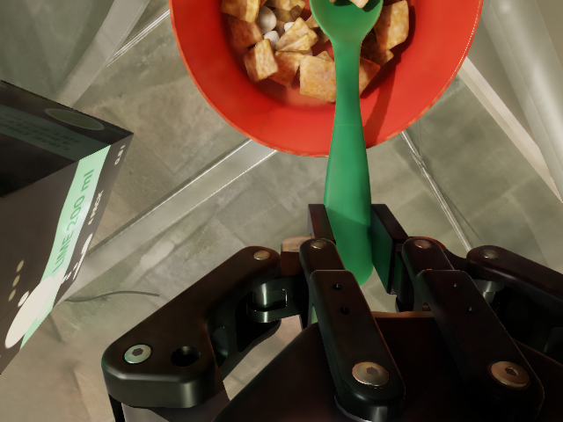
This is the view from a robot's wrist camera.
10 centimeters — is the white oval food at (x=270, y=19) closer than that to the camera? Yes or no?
no
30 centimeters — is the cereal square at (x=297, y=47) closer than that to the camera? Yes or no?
yes
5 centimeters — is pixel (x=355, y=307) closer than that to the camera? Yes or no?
no
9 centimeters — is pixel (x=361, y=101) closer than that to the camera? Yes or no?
no
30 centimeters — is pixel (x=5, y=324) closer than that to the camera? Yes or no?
yes
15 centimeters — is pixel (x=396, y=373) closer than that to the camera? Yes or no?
yes
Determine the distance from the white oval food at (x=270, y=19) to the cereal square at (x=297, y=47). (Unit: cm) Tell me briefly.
Close to 1.8 centimeters.
